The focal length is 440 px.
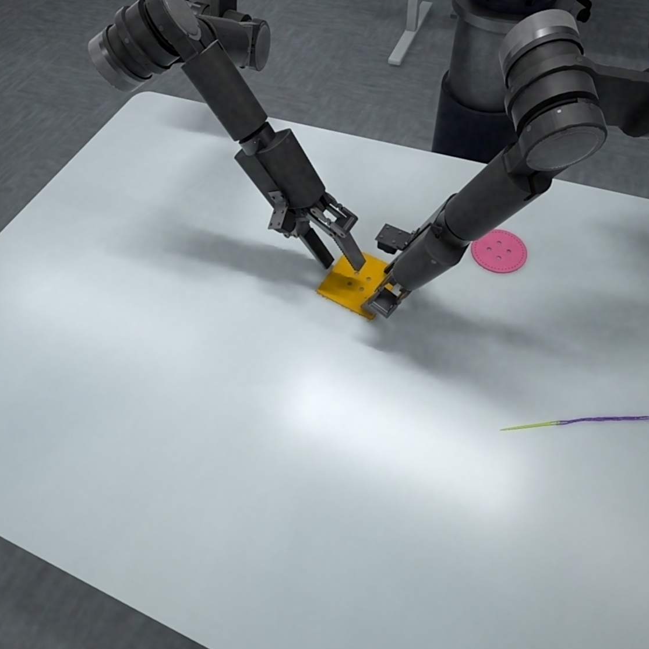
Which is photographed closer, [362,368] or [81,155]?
[362,368]

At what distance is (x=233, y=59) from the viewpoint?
58.6 cm

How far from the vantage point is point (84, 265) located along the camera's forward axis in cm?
70.4

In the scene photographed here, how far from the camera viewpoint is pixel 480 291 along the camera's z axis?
62.4 cm

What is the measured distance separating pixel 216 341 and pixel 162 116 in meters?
0.528

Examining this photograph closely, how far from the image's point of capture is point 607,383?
1.791 ft

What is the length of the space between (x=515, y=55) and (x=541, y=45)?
0.058 feet

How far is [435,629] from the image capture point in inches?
17.57

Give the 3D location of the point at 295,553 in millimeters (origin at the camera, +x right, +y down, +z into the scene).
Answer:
(-30, 246, 489)

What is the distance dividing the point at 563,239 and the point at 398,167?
29.0 cm

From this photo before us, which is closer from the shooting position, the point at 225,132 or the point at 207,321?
the point at 207,321

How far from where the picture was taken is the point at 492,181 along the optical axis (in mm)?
351

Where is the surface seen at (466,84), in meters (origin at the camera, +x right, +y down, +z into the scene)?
(0.247, -0.416, 0.745)

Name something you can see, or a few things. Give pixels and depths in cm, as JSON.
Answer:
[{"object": "pink button", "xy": [502, 267], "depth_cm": 63.7}]

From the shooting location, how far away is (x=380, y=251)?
0.671m

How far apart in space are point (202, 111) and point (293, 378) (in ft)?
1.972

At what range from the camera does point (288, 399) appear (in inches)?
22.51

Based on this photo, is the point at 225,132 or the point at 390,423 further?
the point at 225,132
